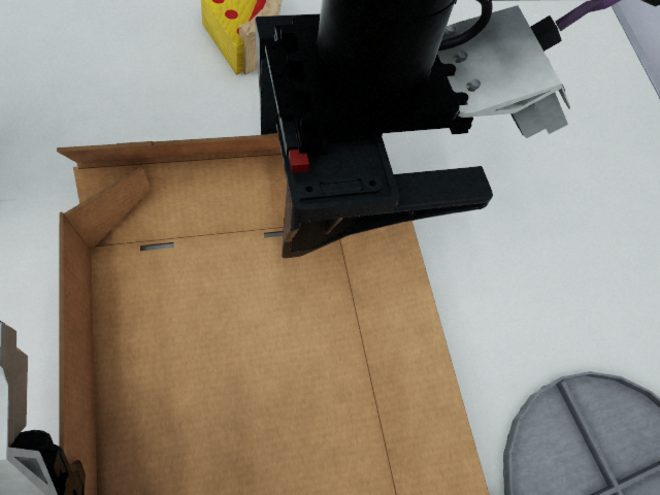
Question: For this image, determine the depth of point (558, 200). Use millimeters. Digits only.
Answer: 510

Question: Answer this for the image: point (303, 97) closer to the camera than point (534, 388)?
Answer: yes

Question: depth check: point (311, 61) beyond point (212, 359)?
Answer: no

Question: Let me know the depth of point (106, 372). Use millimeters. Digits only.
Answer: 371

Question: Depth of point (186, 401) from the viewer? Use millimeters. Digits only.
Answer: 371

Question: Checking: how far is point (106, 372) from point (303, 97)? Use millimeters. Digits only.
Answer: 241

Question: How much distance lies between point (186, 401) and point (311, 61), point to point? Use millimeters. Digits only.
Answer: 243

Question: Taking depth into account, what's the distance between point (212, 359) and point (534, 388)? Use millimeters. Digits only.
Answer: 252

